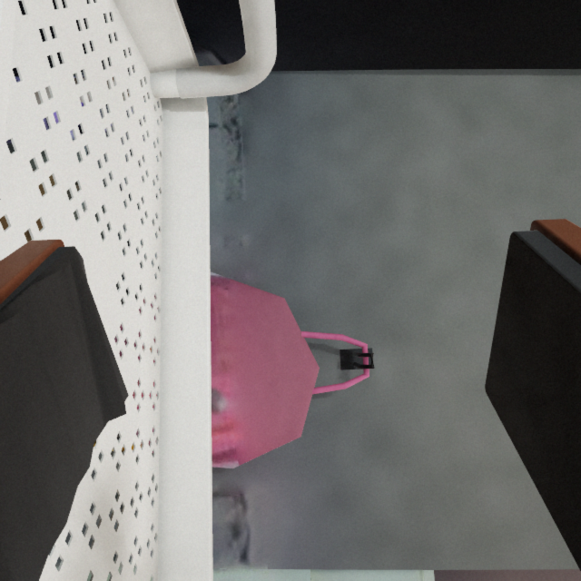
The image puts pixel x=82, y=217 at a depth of 224 millimetres.
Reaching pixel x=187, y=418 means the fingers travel 69 millimetres to the left, 186 millimetres down and 188 millimetres forward.
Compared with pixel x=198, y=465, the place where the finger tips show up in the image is higher.
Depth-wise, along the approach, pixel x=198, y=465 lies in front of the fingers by 170 millimetres.
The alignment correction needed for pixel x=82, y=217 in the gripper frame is 96 millimetres to the left and 38 millimetres down.
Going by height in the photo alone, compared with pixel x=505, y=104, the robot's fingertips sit lower.
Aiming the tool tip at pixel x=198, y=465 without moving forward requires 61 millimetres to the left and 208 millimetres down.
